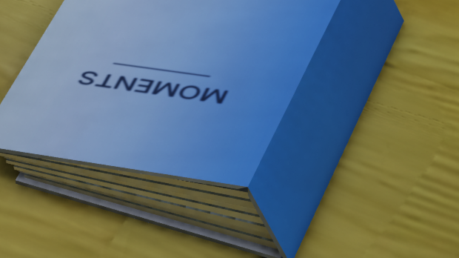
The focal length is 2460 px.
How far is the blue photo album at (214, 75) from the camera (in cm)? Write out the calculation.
Actual size ≈ 13.8 cm
Opposite edges: (61, 4), (349, 138)
Size in pixels = √((349 - 61)² + (138 - 4)²) = 318 px
Distance = focal length × actual size / size in pixels = 2460 × 13.8 / 318 = 106.8 cm
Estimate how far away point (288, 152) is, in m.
0.980
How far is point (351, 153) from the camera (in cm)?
101.7
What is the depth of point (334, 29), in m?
1.023
